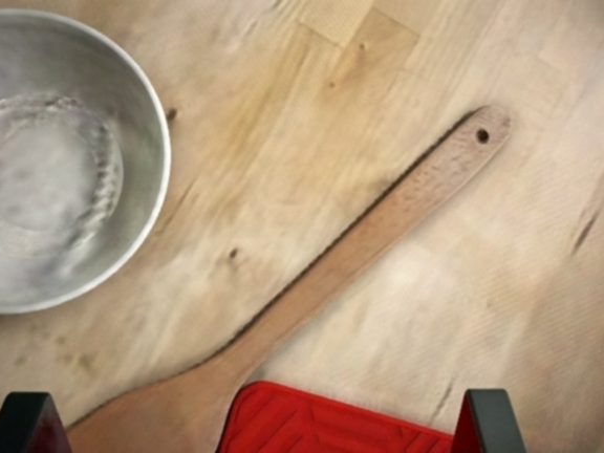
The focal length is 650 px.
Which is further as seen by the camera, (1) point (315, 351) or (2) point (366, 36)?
(2) point (366, 36)

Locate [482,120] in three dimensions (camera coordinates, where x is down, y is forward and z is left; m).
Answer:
(-0.061, 0.373, -0.103)

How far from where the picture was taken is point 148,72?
36.4 cm

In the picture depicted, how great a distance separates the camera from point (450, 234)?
0.37 metres

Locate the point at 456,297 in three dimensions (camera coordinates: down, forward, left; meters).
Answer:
(0.040, 0.366, -0.087)

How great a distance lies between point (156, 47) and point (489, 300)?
23.5 centimetres

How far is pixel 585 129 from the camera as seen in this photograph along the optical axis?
1.270ft

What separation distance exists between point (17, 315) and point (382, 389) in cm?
19.7

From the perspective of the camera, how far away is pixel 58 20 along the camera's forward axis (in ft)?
1.01

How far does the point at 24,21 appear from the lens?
311mm

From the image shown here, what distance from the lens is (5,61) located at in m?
0.33

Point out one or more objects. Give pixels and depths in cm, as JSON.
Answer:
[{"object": "wooden spoon", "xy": [169, 415], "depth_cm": 33.4}, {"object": "white bowl", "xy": [57, 137], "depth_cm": 34.9}]

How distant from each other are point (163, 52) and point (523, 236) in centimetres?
23.0

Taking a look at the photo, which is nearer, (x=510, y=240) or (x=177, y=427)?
(x=177, y=427)

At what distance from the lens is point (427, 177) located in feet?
1.20

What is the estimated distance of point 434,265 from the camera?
36.7cm

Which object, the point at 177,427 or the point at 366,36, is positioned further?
the point at 366,36

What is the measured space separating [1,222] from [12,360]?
7.1 cm
